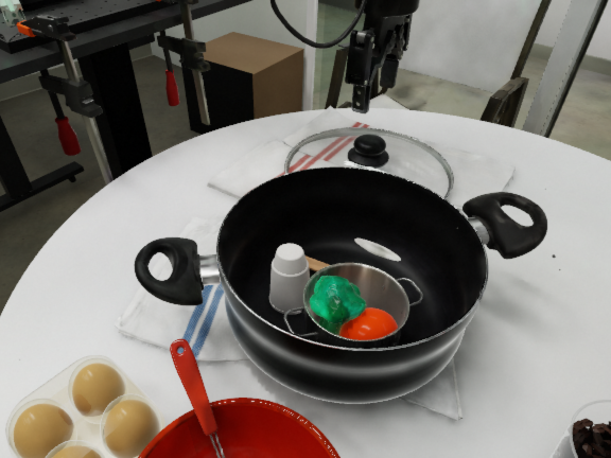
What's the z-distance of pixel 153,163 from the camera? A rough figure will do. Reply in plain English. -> Its depth is about 28 in.
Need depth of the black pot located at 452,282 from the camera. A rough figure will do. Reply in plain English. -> Depth: 19 in.
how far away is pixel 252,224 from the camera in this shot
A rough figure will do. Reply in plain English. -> It's roughly 19 in from the lens.
